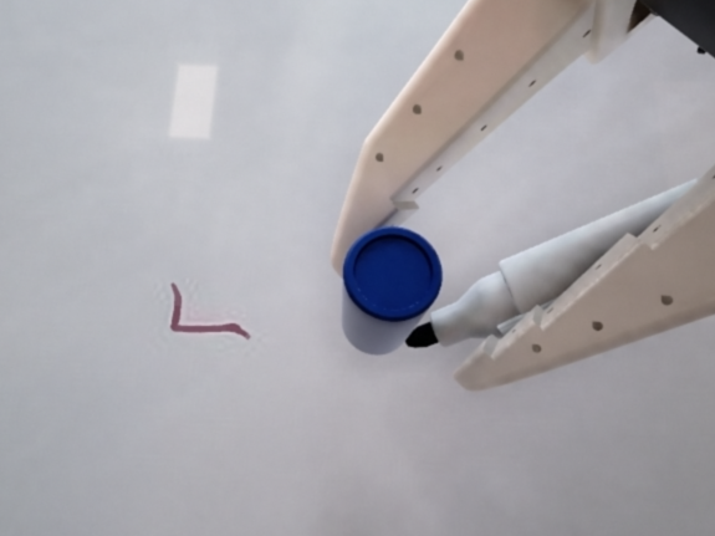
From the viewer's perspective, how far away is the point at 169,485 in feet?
0.412

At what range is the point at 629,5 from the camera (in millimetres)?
73

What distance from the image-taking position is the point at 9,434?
12.9 centimetres

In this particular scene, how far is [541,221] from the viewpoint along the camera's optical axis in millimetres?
149

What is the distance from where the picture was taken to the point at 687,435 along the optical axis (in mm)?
130

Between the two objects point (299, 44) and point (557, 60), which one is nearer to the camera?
point (557, 60)

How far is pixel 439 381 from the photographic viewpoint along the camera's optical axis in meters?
0.134

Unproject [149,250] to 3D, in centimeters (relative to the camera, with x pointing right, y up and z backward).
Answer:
(-6.2, 0.5, -14.6)

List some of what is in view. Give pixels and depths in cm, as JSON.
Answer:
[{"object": "blue cylinder", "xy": [379, 304], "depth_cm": 7.7}]

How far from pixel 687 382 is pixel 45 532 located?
0.590ft

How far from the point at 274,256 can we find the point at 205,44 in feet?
0.260

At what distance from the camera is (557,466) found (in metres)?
0.127

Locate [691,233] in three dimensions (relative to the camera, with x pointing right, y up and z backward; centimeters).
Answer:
(4.7, 0.5, -6.6)

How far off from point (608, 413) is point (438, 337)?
67 millimetres

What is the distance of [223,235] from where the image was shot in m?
0.147

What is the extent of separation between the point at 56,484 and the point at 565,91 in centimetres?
19.3

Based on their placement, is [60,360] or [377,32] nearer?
[60,360]

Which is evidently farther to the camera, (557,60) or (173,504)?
(173,504)
